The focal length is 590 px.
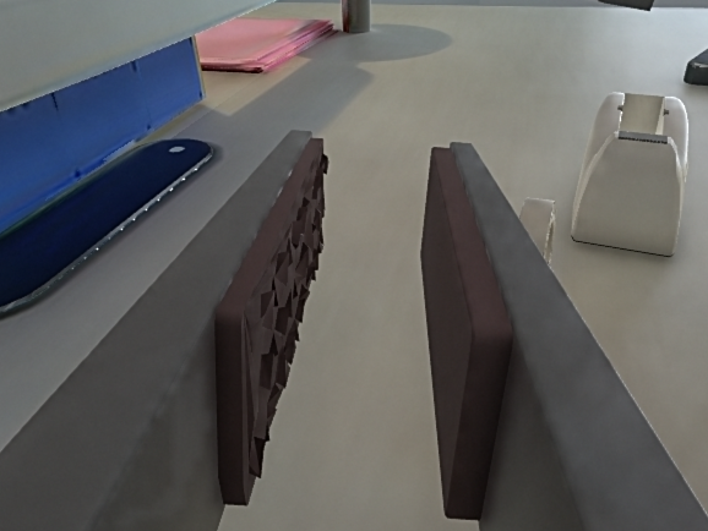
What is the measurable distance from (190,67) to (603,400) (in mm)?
498

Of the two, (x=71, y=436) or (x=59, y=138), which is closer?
(x=71, y=436)

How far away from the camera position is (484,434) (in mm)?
47

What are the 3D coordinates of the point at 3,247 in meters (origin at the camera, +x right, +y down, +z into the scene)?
(-0.177, -0.010, 0.309)

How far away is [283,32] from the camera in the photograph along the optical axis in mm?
678

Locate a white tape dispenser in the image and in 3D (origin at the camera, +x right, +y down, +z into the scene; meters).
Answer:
(630, 126), at (0.167, -0.084, 0.342)

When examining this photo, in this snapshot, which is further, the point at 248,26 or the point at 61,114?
the point at 248,26

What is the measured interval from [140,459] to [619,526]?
0.024m

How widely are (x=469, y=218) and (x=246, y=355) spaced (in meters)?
0.030

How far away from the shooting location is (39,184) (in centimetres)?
34.2

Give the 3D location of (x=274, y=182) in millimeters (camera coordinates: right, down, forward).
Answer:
(-9, -10, 69)

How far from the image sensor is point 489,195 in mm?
69

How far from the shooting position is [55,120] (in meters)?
0.347

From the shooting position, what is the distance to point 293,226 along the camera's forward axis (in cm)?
6.5

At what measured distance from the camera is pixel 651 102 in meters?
0.330

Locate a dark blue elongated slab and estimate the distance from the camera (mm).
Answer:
[87, 209], 341 mm

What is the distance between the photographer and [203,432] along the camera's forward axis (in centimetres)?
4.4

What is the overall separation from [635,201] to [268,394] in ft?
0.832

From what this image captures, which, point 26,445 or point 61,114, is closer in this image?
point 26,445
